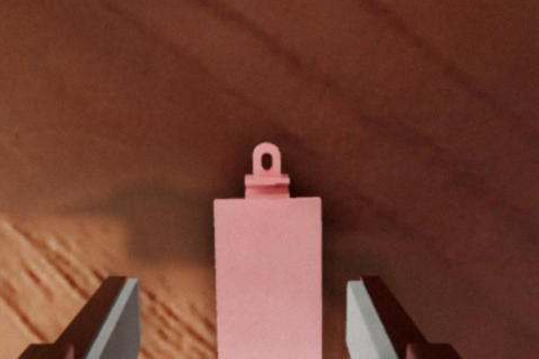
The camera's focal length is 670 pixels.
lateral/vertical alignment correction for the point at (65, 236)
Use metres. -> 0.044 m left and 0.010 m up.
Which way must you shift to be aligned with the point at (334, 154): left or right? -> Right.
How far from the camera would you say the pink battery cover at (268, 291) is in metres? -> 0.161 m.
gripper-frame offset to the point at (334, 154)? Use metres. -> 0.022 m right, 0.030 m up and 0.025 m forward.
